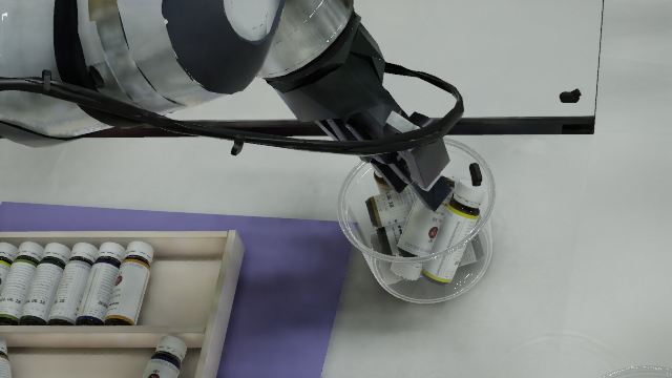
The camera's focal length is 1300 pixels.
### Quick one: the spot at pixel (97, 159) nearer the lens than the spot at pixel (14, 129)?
no

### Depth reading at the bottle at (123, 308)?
1.004 m

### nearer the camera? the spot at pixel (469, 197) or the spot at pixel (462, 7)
the spot at pixel (469, 197)

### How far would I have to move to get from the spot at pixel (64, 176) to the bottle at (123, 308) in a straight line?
0.189 m

